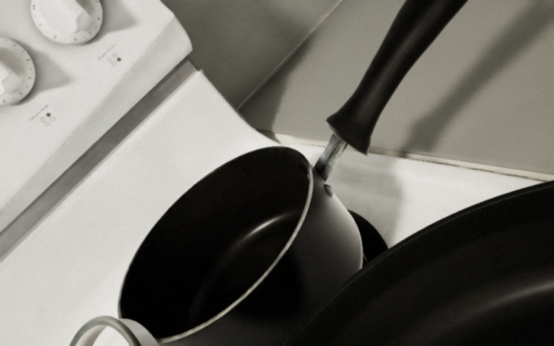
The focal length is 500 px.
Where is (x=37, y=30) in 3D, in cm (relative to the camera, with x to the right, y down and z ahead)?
(-19.5, -11.6, 41.1)

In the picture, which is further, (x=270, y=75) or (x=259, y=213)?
(x=270, y=75)

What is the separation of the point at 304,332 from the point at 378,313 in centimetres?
3.6

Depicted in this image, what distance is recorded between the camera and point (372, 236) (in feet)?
1.069

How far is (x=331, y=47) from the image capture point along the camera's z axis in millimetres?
602

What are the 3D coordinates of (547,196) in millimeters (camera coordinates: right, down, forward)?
(107, 9, 199)

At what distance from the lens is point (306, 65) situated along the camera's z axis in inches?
23.88

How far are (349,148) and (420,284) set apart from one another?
0.685 feet

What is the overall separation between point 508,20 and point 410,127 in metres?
0.128

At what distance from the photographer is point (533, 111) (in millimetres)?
320

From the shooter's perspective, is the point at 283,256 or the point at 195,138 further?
the point at 195,138

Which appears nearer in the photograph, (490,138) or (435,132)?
(490,138)

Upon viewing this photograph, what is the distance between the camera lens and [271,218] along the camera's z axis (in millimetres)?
381

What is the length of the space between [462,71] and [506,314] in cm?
23.5

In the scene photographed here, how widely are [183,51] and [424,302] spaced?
33.1cm

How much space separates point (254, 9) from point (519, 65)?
35.5 cm

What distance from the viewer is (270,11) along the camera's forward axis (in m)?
0.637

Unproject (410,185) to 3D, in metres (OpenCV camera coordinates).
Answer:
(0.088, 0.008, 0.335)

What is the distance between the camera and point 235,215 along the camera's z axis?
14.89 inches

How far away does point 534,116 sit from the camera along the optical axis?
316 mm

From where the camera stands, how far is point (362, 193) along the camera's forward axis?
1.212 ft

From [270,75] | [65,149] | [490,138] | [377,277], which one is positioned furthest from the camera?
[270,75]

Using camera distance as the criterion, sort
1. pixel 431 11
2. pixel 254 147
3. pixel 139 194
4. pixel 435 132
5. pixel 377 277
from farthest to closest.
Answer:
1. pixel 254 147
2. pixel 139 194
3. pixel 435 132
4. pixel 431 11
5. pixel 377 277
